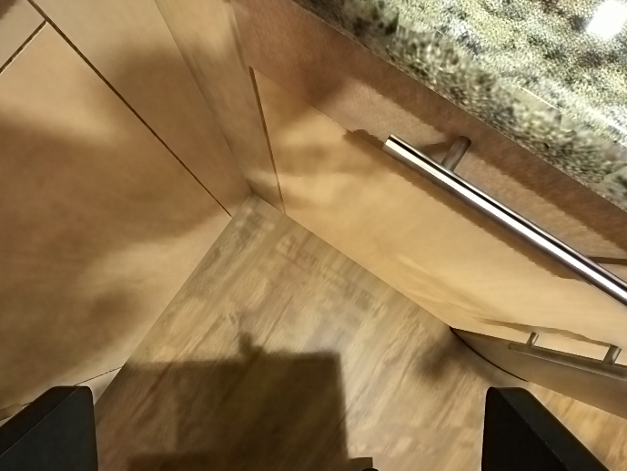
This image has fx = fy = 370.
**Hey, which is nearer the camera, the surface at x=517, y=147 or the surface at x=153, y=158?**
The surface at x=517, y=147.

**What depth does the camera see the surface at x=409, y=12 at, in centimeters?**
13.6 centimetres.

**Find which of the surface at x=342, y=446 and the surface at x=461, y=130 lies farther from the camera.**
The surface at x=342, y=446.

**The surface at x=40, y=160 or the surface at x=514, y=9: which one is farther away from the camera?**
The surface at x=40, y=160.

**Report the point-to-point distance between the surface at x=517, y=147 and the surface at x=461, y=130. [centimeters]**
3.0 centimetres.

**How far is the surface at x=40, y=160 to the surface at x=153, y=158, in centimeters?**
14.7 centimetres.

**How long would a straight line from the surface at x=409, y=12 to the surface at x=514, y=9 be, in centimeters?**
3.6 centimetres.

